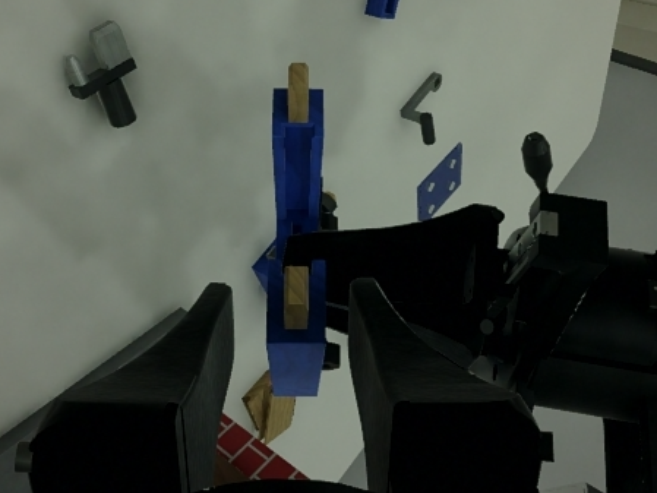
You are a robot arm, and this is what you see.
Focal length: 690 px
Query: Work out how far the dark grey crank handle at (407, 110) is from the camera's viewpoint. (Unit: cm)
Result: I'd estimate 48.6 centimeters.
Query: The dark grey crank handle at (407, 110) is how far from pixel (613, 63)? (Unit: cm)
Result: My estimate is 80.2 centimeters.
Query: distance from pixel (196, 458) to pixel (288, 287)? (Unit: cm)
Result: Roughly 5.4 centimeters.
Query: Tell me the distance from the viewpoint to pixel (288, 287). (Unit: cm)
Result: 16.9 centimeters from the camera.
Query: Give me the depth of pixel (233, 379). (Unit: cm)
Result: About 45.8 centimeters from the camera.
